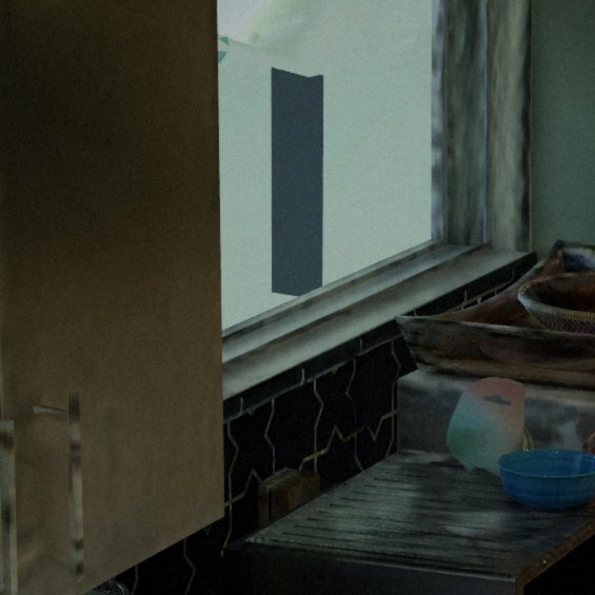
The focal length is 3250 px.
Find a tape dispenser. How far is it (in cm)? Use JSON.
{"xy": [502, 425], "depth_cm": 348.9}
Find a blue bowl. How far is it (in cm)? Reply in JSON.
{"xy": [557, 471], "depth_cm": 344.9}
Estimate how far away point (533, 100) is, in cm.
424.6
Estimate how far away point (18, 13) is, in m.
2.311
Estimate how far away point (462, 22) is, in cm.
425.5
